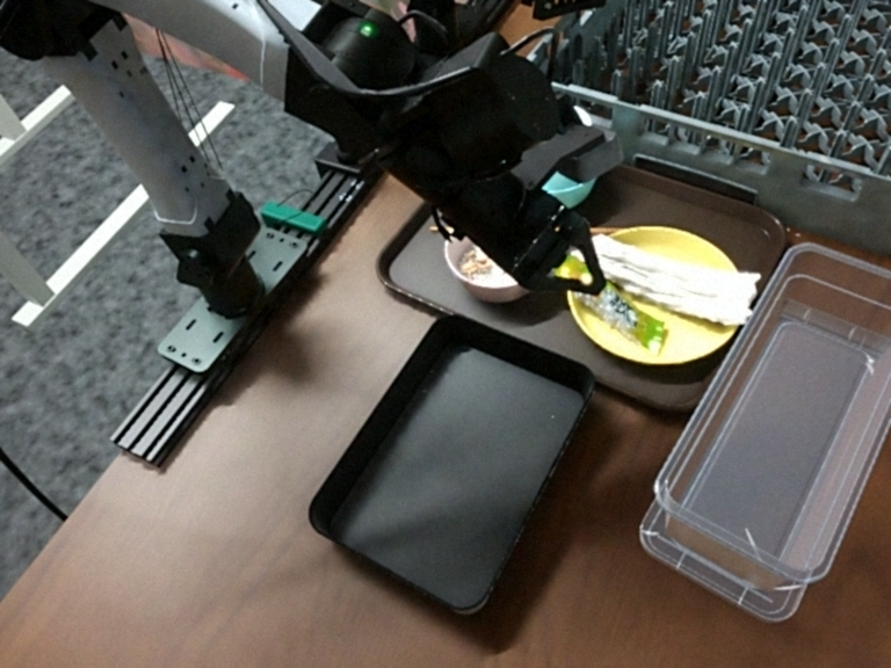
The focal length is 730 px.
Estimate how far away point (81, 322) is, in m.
1.89
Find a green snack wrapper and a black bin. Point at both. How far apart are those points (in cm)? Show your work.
Green snack wrapper: pixel (605, 305), depth: about 78.5 cm
Black bin: pixel (388, 505), depth: about 70.7 cm
Offset across the image: about 30.1 cm
Depth offset = 78.5 - 70.7 = 7.8 cm
Distance = sqrt(offset across the image^2 + depth offset^2) = sqrt(30.1^2 + 7.8^2) = 31.1 cm
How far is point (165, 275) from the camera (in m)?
1.95
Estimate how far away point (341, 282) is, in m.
0.88
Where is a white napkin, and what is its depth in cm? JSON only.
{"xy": [663, 282], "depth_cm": 79.2}
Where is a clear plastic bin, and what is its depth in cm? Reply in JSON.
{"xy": [828, 349], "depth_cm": 74.7}
